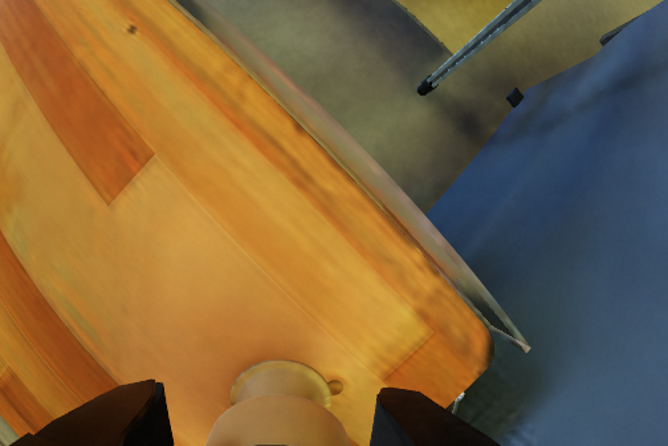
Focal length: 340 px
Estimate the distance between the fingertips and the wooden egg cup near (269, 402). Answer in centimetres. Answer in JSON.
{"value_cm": 1.6}

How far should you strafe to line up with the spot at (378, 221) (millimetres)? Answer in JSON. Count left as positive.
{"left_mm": -40}

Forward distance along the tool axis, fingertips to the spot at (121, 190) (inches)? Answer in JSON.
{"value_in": 1.9}

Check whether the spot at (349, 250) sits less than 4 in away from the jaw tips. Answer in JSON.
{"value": true}

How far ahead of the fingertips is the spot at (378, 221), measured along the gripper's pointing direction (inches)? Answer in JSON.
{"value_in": 1.9}

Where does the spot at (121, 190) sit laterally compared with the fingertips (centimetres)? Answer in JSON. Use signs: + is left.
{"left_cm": 6.4}

